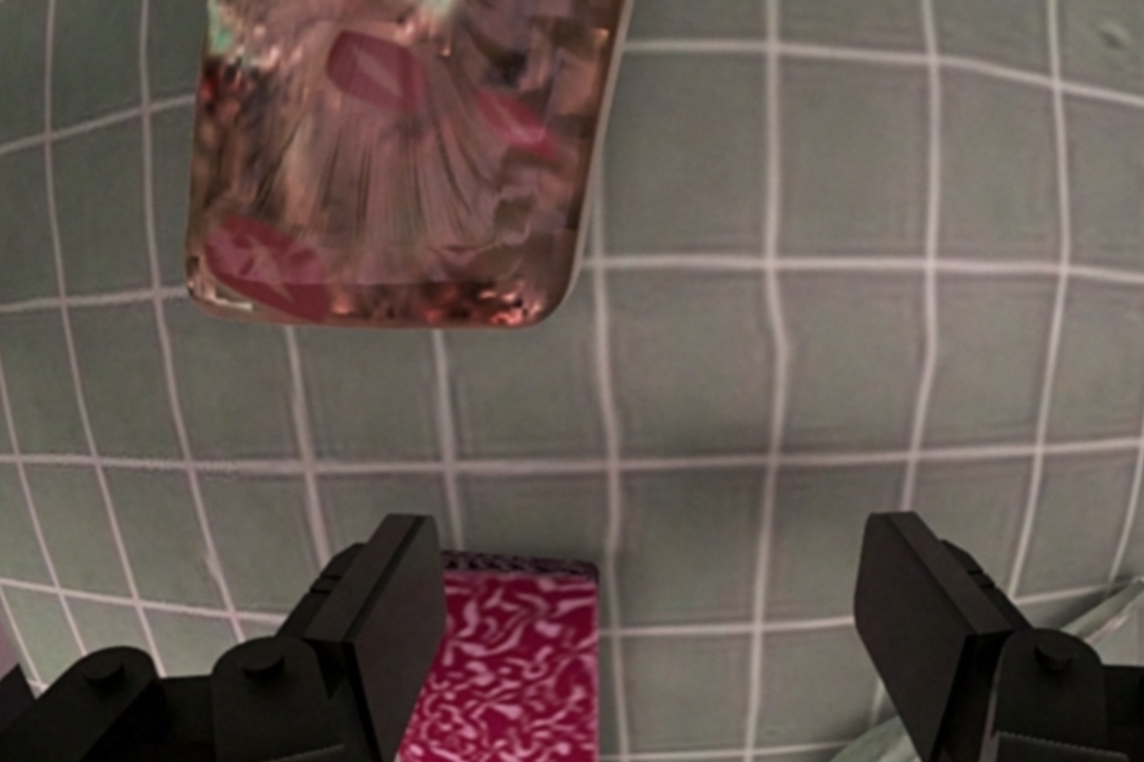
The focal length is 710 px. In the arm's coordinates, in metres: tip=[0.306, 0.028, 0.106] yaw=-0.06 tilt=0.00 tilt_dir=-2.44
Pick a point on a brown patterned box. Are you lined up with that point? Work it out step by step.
Brown patterned box: pixel (432, 33)
Spot straight below the gripper: (644, 442)
Error right in the image ~ -0.037 m
Error up in the image ~ 0.086 m
Image right, in the arm's axes = (cos(yaw), sin(yaw)) = (cos(-0.06), sin(-0.06)) = (0.998, -0.060)
Image up, in the arm's axes = (-sin(yaw), cos(yaw)) = (0.060, 0.998)
Move = error right * image right + error up * image up = -0.037 * (0.998, -0.060) + 0.086 * (0.060, 0.998) = (-0.032, 0.088) m
Target = tip + move = (0.306, 0.028) + (-0.032, 0.088) = (0.274, 0.116) m
Distance to move = sqrt((-0.032)**2 + 0.088**2) = 0.094 m
Lined up (within 0.02 m)? 0.094 >= 0.02, so no
